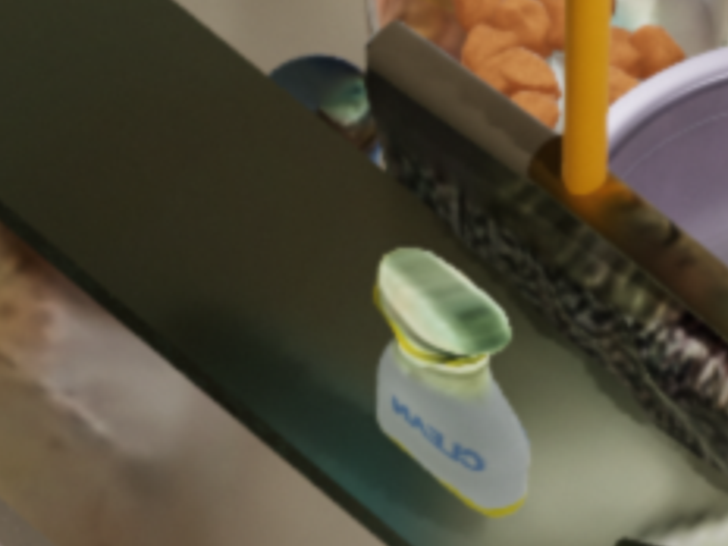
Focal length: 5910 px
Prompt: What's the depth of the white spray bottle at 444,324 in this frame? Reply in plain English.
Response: The z-distance from the camera to the white spray bottle at 444,324 is 11.3 feet.

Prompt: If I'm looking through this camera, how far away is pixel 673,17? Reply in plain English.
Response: Pixel 673,17 lies at roughly 15.2 feet from the camera.

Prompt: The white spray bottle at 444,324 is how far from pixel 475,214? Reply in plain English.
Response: Taking depth into account, pixel 475,214 and the white spray bottle at 444,324 are 0.9 feet apart.

